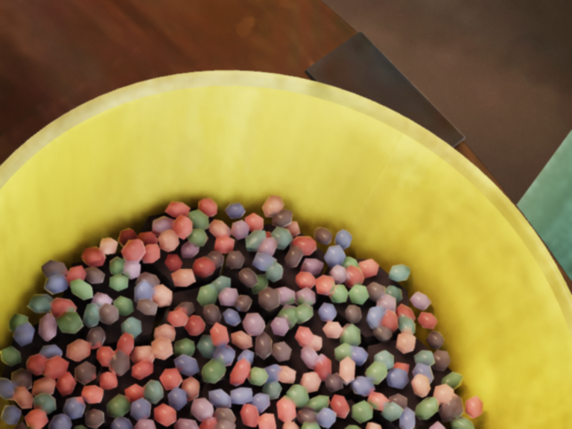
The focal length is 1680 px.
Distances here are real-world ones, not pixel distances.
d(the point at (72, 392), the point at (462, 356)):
11.3 centimeters
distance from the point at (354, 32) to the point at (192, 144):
11.0 centimeters
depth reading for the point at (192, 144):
47.0 centimeters
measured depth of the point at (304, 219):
49.1 centimeters
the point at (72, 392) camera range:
44.6 centimeters
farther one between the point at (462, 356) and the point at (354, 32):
the point at (354, 32)
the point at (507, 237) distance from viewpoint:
46.5 centimeters
